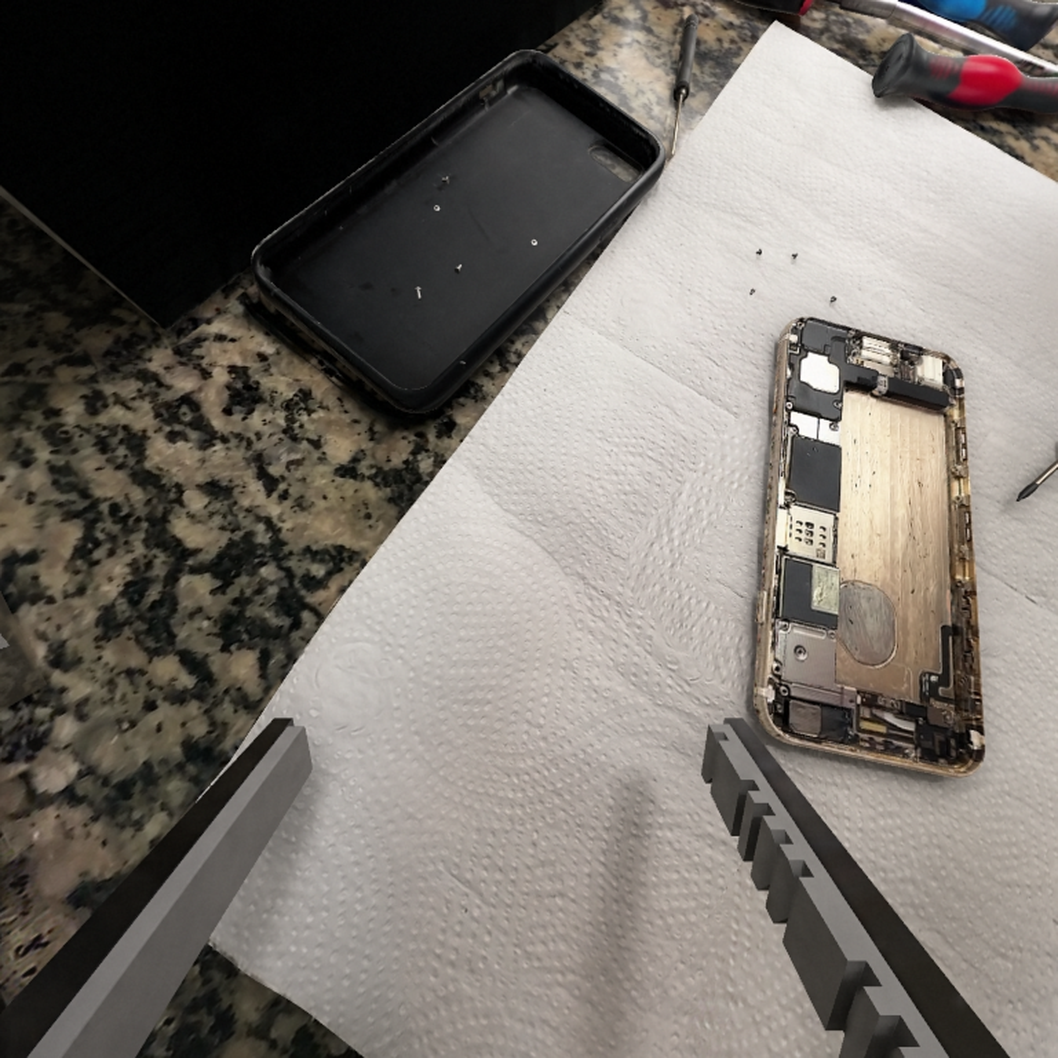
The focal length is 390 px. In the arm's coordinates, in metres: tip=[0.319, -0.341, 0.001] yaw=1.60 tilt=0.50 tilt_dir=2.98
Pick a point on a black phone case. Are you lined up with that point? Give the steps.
Black phone case: at (380, 258)
Where the gripper would land: (503, 712)
Offset right in the picture ≈ -0.043 m
Offset up in the picture ≈ 0.140 m
Picture right, in the arm's axes = (cos(yaw), sin(yaw)) = (cos(1.60), sin(1.60)) = (-0.029, 1.000)
Picture up, in the arm's axes = (-sin(yaw), cos(yaw)) = (-1.000, -0.029)
Move = offset right × picture right + offset up × picture up = -0.043 × (-0.029, 1.000) + 0.140 × (-1.000, -0.029) = (-0.139, -0.047) m
Target = tip + move = (0.319, -0.341) + (-0.139, -0.047) = (0.180, -0.388) m
Distance to move = √((-0.139)² + (-0.047)²) = 0.147 m
Lined up (within 0.02 m)? 0.147 ≥ 0.02, so no
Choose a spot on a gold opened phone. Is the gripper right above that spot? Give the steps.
Gold opened phone: at (878, 617)
Where the gripper would land: (503, 712)
Offset right in the picture ≈ 0.114 m
Offset up in the picture ≈ 0.025 m
Picture right, in the arm's axes = (cos(yaw), sin(yaw)) = (cos(1.60), sin(1.60)) = (-0.029, 1.000)
Picture up, in the arm's axes = (-sin(yaw), cos(yaw)) = (-1.000, -0.029)
Move = offset right × picture right + offset up × picture up = 0.114 × (-0.029, 1.000) + 0.025 × (-1.000, -0.029) = (-0.028, 0.113) m
Target = tip + move = (0.319, -0.341) + (-0.028, 0.113) = (0.291, -0.228) m
Distance to move = √((-0.028)² + 0.113²) = 0.116 m
Lined up (within 0.02 m)? 0.116 ≥ 0.02, so no
